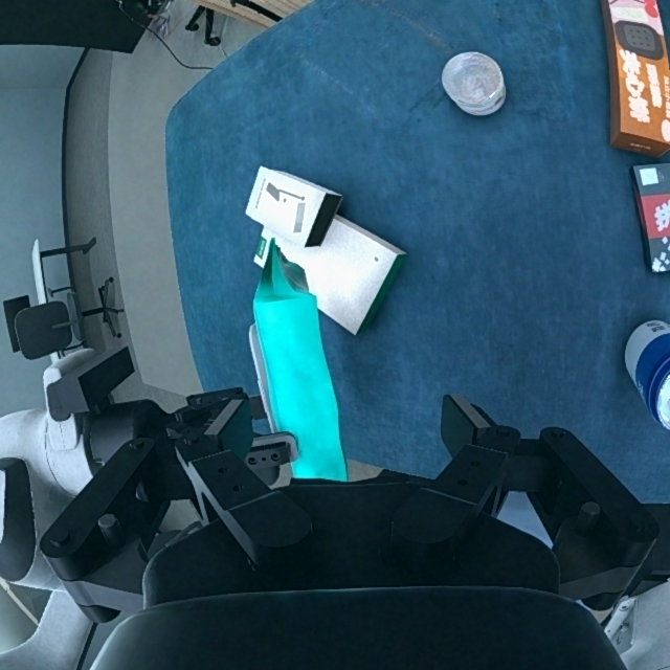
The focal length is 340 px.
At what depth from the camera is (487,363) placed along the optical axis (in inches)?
13.13

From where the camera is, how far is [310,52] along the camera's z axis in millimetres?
343

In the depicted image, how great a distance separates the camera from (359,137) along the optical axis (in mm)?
347

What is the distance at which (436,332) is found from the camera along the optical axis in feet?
1.181

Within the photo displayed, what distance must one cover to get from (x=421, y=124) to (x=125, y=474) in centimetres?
38.0

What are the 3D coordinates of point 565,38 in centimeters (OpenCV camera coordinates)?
(22.9, -29.5, 18.1)

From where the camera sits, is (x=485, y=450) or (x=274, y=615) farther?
(x=485, y=450)

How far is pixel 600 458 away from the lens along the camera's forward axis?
0.893 ft

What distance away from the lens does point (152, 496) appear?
0.297 ft

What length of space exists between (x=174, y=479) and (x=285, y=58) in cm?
52.4

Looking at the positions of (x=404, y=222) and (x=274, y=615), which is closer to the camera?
(x=274, y=615)

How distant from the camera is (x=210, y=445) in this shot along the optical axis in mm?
96

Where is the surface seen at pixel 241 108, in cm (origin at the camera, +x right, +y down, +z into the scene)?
(-14.9, -36.0, 43.5)

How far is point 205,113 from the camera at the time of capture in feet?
1.586

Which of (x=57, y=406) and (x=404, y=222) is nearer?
(x=57, y=406)

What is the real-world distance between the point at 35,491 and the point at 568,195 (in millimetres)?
534

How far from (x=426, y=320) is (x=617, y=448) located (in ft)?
0.881

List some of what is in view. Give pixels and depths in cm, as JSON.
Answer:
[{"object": "turquoise pouch", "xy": [310, 388], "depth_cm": 20.9}]
